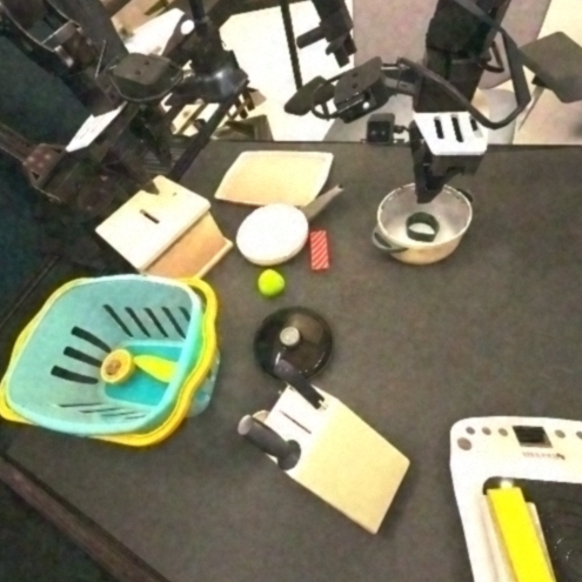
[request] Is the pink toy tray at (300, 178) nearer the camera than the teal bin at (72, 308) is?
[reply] no
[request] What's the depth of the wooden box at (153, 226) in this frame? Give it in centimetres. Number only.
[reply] 47.6
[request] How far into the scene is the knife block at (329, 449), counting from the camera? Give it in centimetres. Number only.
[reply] 26.8
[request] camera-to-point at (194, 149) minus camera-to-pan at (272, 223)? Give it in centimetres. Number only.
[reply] 17.2
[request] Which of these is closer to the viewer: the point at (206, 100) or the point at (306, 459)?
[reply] point at (306, 459)
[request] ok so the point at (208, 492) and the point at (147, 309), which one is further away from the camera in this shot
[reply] point at (147, 309)
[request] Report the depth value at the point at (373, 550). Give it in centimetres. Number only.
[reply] 32.1
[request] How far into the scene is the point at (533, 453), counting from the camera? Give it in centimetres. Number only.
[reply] 31.3
